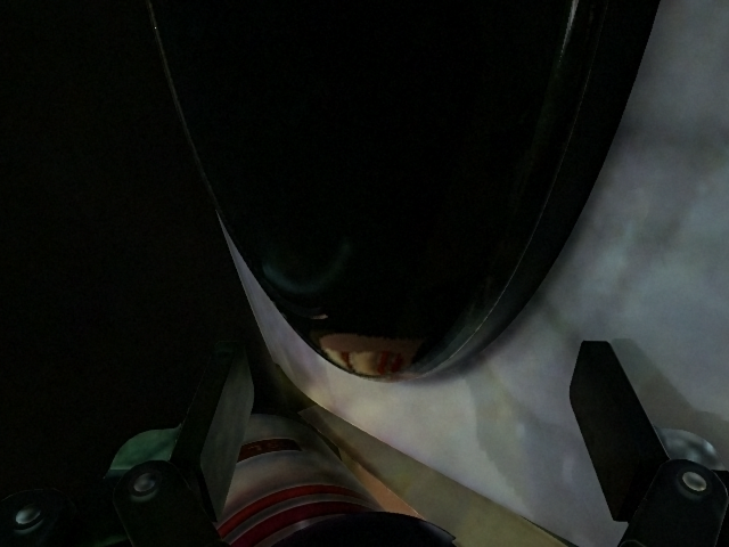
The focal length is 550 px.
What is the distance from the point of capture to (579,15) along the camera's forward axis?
4.33 inches

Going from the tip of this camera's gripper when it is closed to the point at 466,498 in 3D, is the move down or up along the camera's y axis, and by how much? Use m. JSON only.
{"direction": "down", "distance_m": 0.182}

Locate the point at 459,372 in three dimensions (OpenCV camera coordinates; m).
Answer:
(0.042, 0.044, 0.240)

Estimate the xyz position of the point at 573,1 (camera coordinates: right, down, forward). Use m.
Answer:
(0.042, -0.055, 0.109)

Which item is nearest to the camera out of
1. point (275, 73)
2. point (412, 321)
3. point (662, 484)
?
point (662, 484)

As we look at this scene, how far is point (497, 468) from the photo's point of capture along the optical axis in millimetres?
246

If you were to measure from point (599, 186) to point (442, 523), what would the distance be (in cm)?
38.9

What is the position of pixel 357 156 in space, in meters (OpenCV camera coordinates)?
(-0.002, -0.041, 0.192)

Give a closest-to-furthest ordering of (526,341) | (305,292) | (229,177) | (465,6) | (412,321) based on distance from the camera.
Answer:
(465,6) → (526,341) → (412,321) → (305,292) → (229,177)

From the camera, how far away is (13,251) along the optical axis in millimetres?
751

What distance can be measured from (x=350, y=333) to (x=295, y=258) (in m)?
0.06

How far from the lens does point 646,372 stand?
0.483 feet

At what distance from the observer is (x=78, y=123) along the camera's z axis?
786 millimetres

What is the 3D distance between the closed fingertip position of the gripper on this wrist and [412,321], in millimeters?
58

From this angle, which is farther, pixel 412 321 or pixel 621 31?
pixel 412 321

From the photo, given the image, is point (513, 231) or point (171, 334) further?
point (171, 334)

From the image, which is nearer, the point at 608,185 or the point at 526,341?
the point at 608,185

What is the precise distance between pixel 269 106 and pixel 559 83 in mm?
165

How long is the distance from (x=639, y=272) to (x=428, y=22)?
8.2 centimetres

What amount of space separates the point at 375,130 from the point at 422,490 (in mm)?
428

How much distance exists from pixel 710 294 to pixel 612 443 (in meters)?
0.04

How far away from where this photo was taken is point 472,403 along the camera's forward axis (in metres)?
0.24

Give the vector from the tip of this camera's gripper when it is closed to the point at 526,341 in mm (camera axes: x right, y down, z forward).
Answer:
(44, 7, 35)

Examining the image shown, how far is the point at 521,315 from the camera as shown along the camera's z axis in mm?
187

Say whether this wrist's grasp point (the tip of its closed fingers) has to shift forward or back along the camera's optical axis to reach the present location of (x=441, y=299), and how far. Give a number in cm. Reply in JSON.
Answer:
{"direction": "forward", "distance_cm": 3.5}

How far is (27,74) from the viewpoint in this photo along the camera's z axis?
2.517ft

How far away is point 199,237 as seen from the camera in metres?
0.84
